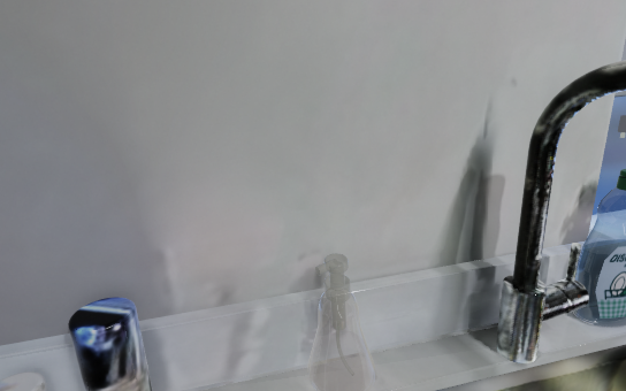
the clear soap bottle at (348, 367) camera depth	47.6 cm
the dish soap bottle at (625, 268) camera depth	55.7 cm
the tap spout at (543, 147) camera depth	44.6 cm
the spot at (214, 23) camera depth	40.0 cm
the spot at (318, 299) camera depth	51.1 cm
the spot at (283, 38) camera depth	42.1 cm
